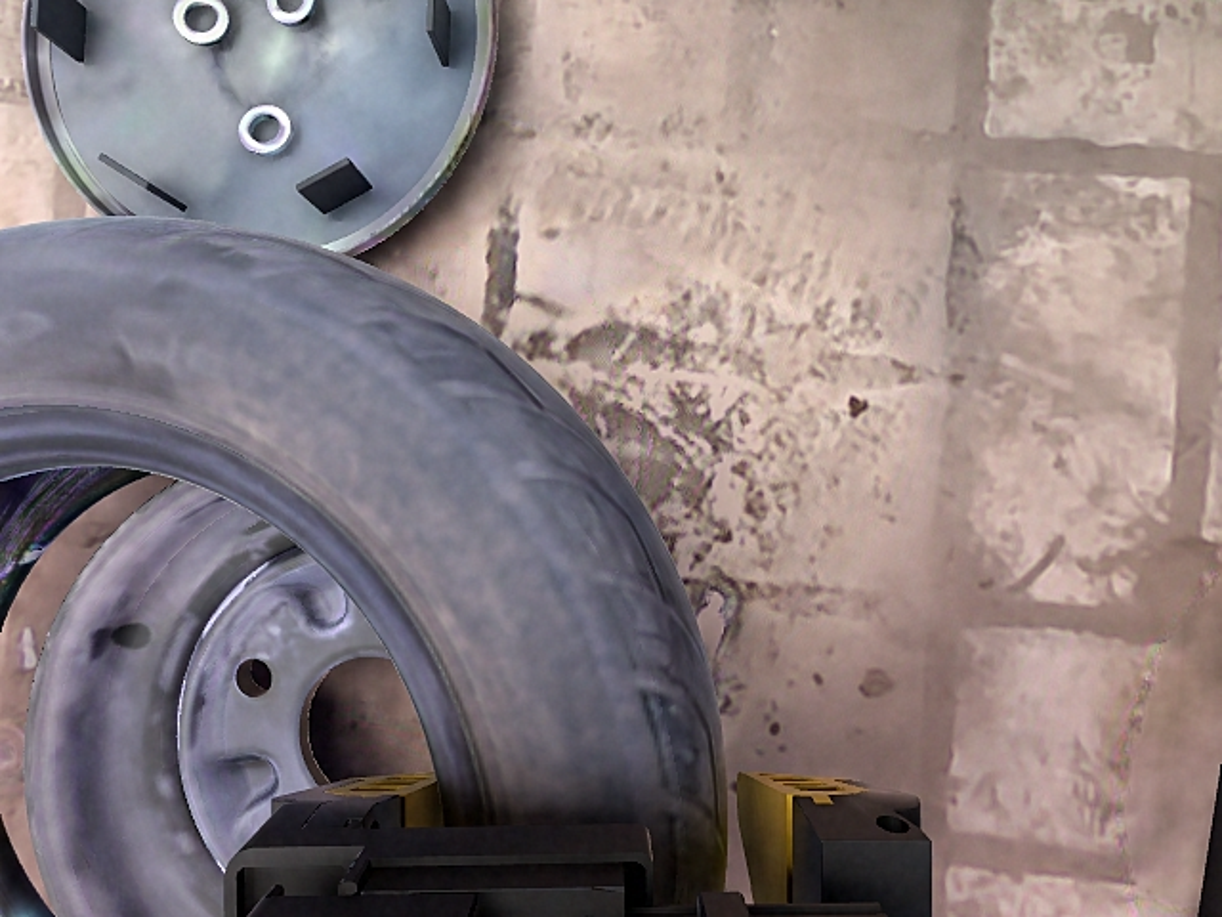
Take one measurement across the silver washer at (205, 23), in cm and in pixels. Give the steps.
Real span ≈ 2.4 cm
Endpoints: (174, 23), (231, 23)
Span in pixels = 231 - 174 = 57 px
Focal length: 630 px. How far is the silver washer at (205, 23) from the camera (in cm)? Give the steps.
Distance from the camera = focal length × real span / span in pixels = 630 × 2.4 / 57 = 26.5 cm
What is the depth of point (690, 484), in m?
0.274
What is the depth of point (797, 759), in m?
0.269
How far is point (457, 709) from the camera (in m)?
0.147
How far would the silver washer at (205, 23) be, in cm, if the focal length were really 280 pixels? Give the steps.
Distance from the camera = focal length × real span / span in pixels = 280 × 2.4 / 57 = 11.8 cm
